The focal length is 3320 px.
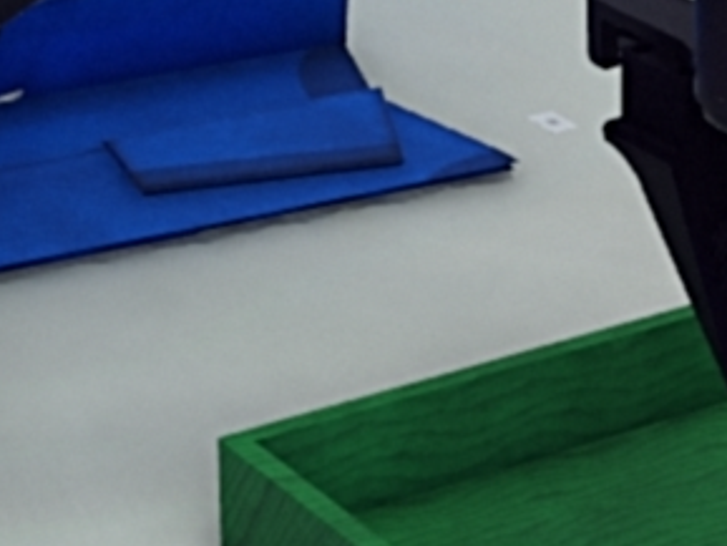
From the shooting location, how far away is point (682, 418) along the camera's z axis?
107.2 cm

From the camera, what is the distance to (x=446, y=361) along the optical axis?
112.3 cm

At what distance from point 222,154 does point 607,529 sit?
0.307m

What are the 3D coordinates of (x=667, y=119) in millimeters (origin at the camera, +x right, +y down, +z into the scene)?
(81, -41, 880)

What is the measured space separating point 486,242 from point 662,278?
70 mm

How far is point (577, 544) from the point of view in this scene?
3.268 feet

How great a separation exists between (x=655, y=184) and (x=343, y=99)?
43.0cm

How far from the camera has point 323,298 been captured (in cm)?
117.0

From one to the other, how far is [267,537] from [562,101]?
412mm

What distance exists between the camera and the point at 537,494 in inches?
40.38

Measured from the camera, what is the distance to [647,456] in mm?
1048

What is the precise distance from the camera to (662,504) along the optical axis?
101.9 cm

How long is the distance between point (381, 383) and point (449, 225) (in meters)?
0.135

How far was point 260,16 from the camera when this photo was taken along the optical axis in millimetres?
1346

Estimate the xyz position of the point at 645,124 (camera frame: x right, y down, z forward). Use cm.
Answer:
(7.5, -4.0, 88.9)

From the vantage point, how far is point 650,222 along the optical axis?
1.229 meters

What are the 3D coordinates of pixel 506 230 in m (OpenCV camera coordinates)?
(0.053, -0.016, 1.223)
